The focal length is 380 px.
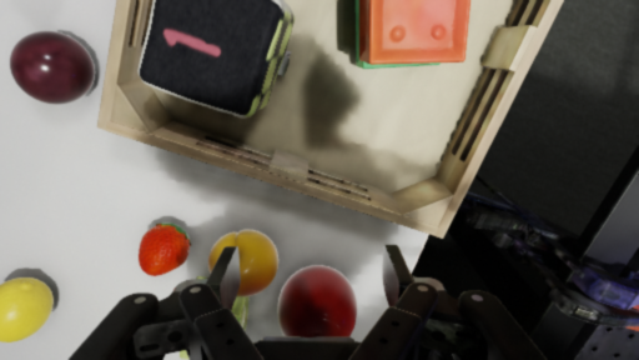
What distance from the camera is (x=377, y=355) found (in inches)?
4.17

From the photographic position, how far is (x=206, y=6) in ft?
0.75

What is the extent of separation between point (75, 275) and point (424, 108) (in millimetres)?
376

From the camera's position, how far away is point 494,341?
118mm

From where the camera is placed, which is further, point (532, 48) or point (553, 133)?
point (553, 133)

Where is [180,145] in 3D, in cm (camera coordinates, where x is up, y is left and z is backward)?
(2.6, 10.4, -28.5)

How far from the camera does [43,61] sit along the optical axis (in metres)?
0.27

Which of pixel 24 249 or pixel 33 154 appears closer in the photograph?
pixel 33 154

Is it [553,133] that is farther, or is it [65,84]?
[553,133]

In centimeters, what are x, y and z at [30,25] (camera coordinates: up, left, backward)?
(12.4, 23.2, -30.7)

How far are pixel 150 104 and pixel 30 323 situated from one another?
0.24 meters

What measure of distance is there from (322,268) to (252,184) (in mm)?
102

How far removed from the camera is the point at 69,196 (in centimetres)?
35.6

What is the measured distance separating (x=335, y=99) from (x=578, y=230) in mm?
1199

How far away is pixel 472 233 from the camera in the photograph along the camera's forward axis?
27.77 inches

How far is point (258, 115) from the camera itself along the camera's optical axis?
0.33 m

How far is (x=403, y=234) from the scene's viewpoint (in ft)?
1.22

